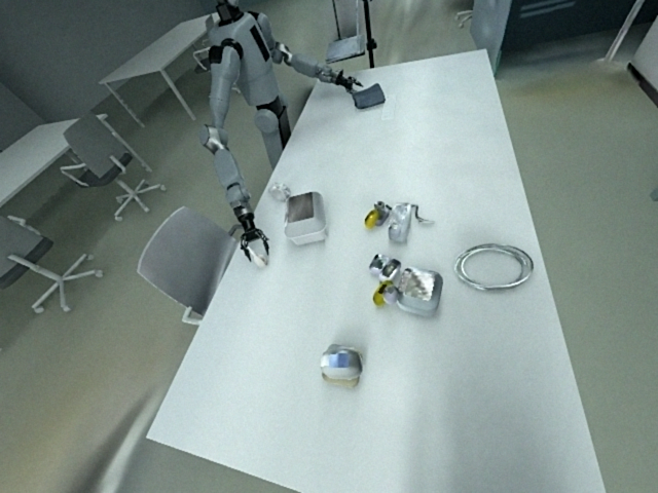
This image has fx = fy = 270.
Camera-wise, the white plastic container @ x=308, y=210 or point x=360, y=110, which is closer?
white plastic container @ x=308, y=210
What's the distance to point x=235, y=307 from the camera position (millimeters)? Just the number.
1043
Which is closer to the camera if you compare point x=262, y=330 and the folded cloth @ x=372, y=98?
point x=262, y=330
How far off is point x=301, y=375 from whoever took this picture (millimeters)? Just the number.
837
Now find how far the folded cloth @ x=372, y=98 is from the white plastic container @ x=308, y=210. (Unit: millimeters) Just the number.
1027
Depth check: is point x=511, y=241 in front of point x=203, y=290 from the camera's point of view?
yes
